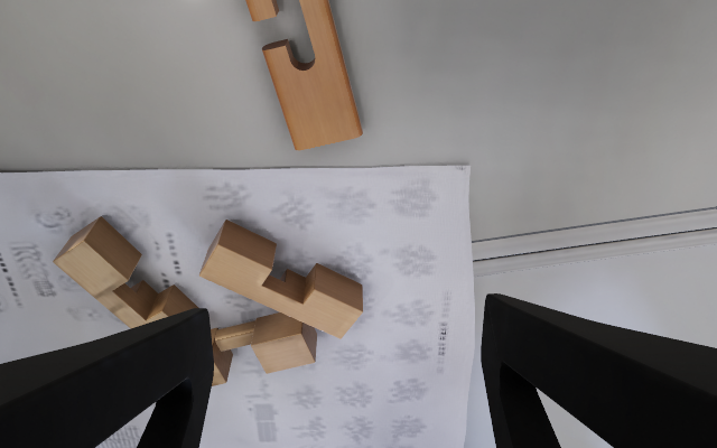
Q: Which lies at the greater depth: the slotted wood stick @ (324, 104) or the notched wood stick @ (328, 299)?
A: Looks like the notched wood stick.
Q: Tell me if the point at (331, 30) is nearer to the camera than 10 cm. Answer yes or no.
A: No.
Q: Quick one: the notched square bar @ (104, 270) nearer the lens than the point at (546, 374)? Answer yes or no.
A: No.
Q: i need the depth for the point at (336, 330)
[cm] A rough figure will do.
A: Around 27 cm.
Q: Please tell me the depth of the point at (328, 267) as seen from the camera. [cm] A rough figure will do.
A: It's roughly 28 cm from the lens.
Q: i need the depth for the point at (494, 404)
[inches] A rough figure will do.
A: 4 in, roughly.
